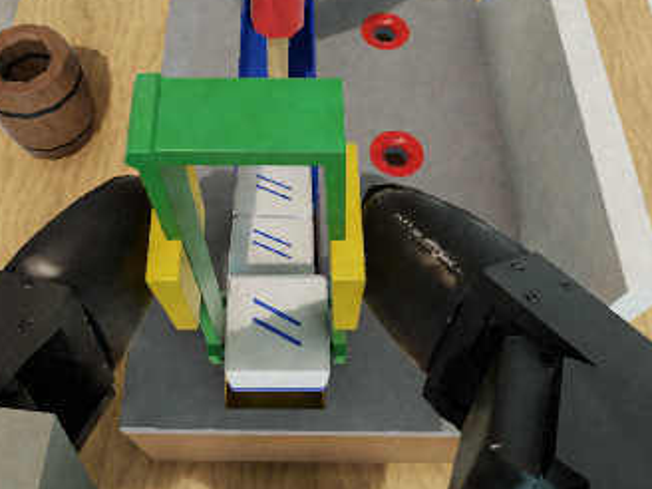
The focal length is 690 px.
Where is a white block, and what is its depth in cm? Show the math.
Pixel: (265, 323)
Edge pixels: (277, 276), (277, 391)
Apparent size = 391 - 276 = 115 px
Actual size ≈ 2.9 cm
Depth = focal length × actual size / apparent size = 690 × 2.9 / 115 = 17.4 cm
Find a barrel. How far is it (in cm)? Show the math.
Pixel: (36, 72)
Edge pixels: (15, 26), (59, 158)
Apparent size = √((59 - 15)² + (158 - 26)²) = 139 px
Actual size ≈ 6.1 cm
Depth = focal length × actual size / apparent size = 690 × 6.1 / 139 = 30.3 cm
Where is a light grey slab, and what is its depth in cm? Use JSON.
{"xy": [587, 173], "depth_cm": 17.7}
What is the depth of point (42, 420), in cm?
8.3
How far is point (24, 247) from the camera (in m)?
0.11
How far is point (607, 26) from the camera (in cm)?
35.6
